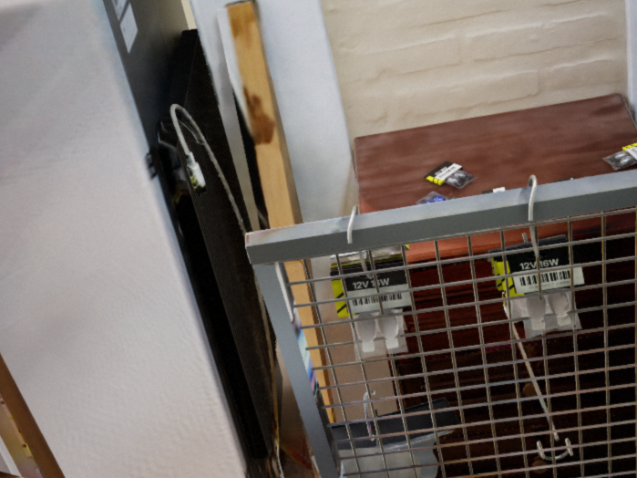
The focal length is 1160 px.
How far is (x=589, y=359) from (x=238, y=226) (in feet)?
2.588

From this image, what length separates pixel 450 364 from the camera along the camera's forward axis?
1951 millimetres

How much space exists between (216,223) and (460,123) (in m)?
0.485

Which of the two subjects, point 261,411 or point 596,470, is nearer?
point 596,470

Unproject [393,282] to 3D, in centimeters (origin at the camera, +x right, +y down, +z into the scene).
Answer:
(5.7, 3.3, 89.3)

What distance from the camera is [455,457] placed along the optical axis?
2.081m

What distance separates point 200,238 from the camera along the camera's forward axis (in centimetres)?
203.4

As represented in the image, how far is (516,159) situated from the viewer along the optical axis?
198.6cm

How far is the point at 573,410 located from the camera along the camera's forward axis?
984 millimetres

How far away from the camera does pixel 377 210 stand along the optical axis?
1941mm

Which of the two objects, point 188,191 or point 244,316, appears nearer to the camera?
point 188,191

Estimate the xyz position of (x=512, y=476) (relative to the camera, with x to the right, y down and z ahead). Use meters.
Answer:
(0.353, 0.432, 2.110)

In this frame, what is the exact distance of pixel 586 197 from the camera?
2.637 ft

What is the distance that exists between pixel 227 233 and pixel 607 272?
76.6 centimetres

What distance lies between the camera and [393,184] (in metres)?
1.994

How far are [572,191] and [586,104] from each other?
1328 millimetres

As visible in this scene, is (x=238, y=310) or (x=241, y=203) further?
(x=241, y=203)
